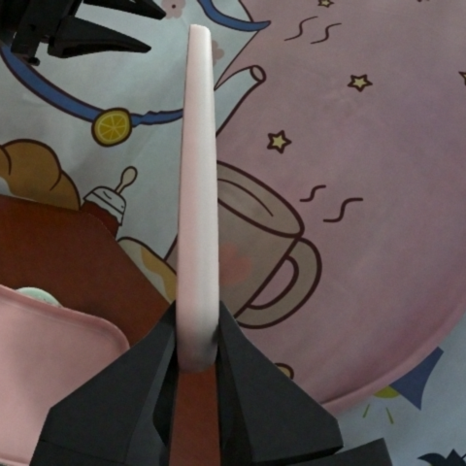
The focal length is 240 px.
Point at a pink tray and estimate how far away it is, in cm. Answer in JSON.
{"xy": [202, 327], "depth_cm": 7.9}
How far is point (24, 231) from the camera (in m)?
0.354
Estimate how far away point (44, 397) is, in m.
0.133
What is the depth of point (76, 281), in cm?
33.9
